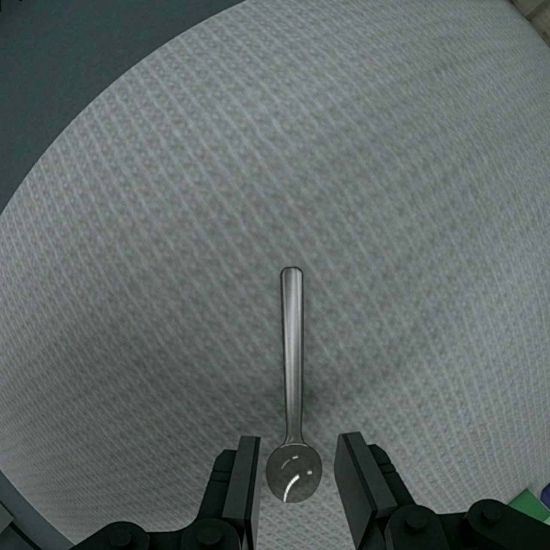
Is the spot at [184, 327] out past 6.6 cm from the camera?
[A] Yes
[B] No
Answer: [A]
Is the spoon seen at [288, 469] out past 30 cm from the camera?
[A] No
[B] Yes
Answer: [A]
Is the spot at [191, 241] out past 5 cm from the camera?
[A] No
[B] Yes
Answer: [B]
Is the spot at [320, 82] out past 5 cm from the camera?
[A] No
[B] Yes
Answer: [B]
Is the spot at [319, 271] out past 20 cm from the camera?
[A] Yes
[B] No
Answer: [B]
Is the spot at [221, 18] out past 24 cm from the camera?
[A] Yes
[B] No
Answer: [B]
